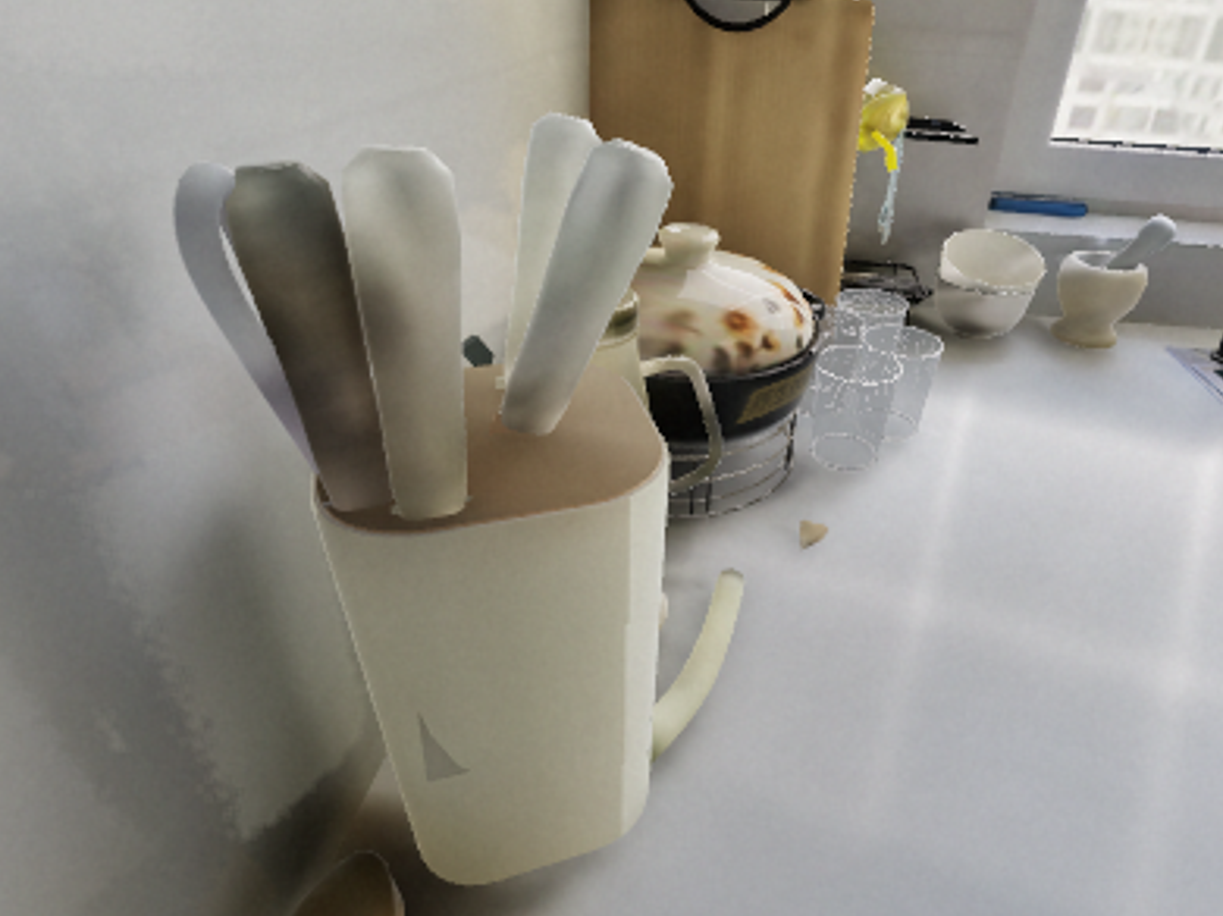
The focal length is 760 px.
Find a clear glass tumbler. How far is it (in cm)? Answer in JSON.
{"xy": [845, 390], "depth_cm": 66.0}
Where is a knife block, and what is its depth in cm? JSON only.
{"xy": [566, 685], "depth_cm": 31.0}
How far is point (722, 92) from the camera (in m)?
0.767
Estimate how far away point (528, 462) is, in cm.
28.6
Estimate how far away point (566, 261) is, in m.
0.259
